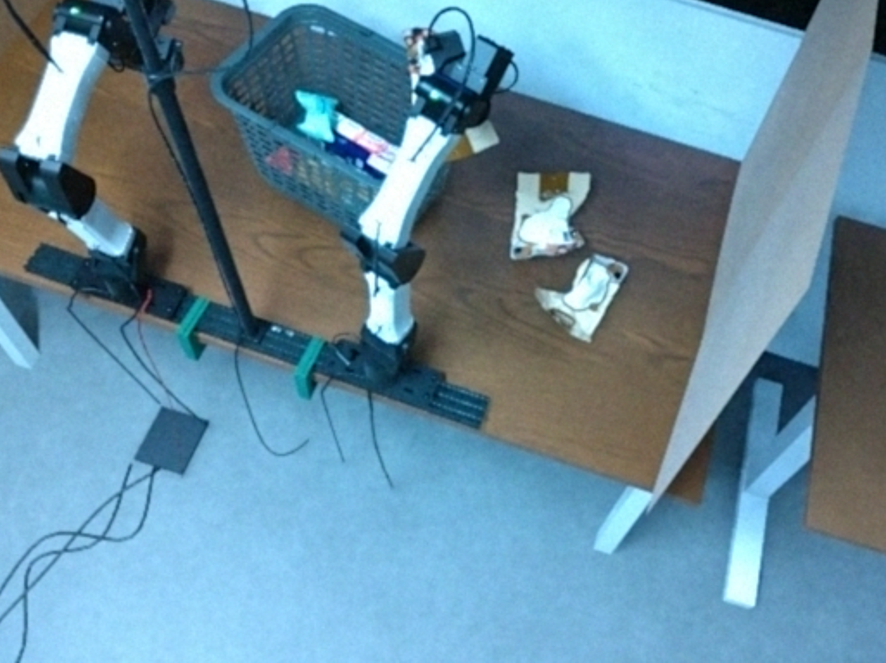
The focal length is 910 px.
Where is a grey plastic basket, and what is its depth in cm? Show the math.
Position in the image: (396, 54)
Endpoints: (268, 182), (359, 23)
Apparent size = sqrt((359 - 268)**2 + (182 - 23)**2) = 183 px
Real size ~ 36.3 cm
Depth = focal length * real size / apparent size = 910 * 36.3 / 183 = 180.5 cm
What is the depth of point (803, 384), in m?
2.599
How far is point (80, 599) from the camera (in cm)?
207.5
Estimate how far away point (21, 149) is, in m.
1.255
